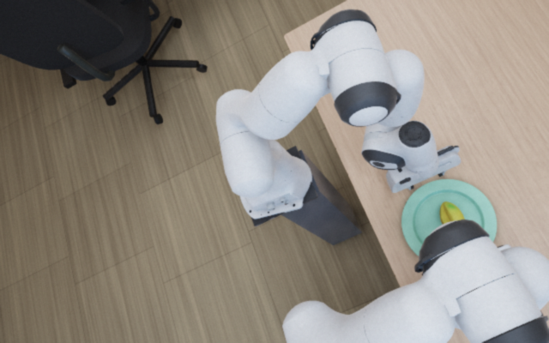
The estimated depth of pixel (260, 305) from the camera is 7 feet.
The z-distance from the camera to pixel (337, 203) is 5 feet.
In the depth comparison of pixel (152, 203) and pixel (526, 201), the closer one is pixel (526, 201).
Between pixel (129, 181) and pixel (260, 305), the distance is 3 feet.
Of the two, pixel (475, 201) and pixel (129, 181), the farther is pixel (129, 181).
